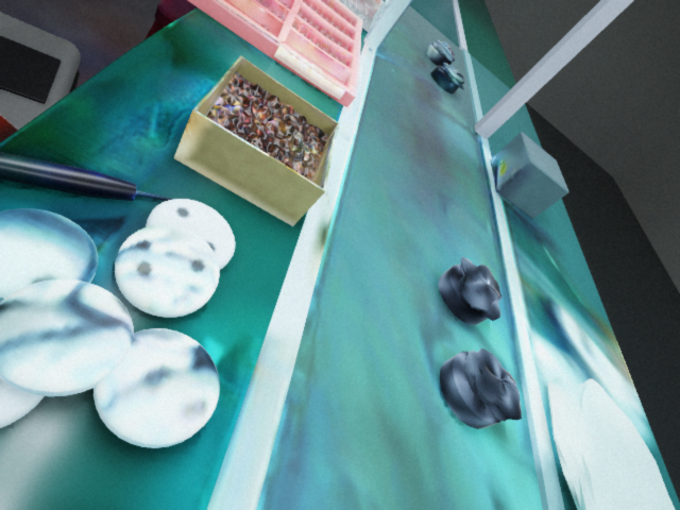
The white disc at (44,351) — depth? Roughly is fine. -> 28 centimetres
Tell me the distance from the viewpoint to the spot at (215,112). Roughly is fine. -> 54 centimetres
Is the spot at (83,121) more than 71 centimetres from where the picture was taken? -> no
